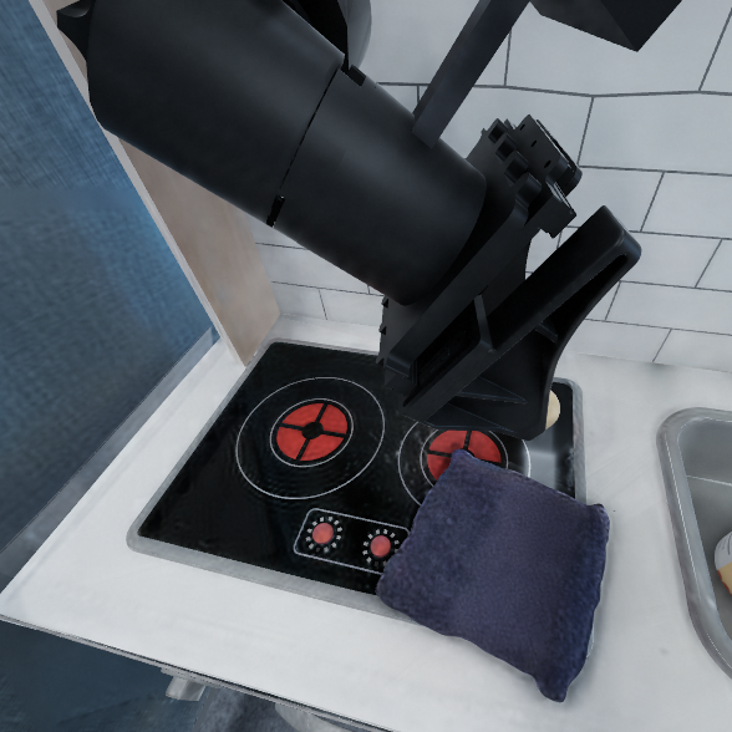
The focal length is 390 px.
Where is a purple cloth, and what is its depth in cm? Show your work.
Pixel: (498, 550)
Edges: (470, 641), (556, 490)
Apparent span = √((556 - 470)² + (641 - 490)²) = 174 px
Actual span ≈ 9.7 cm
Distance from the camera = focal length · actual span / apparent span = 390 · 9.7 / 174 = 21.7 cm
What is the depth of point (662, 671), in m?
0.189
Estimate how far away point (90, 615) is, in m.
0.211
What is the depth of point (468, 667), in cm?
19.2
